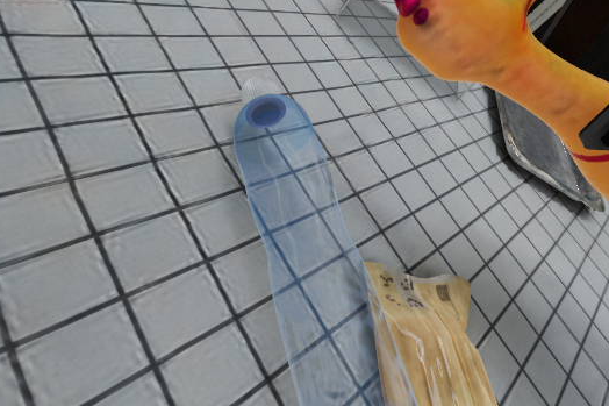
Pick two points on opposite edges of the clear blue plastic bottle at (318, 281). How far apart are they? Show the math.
Actual size ≈ 5.1 cm
Endpoints: (273, 297), (364, 266)
Size in the image = sqrt((364 - 273)^2 + (297 - 266)^2) = 96 px
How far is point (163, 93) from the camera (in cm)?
21.7
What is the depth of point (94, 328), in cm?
14.1
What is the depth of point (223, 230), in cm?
18.9
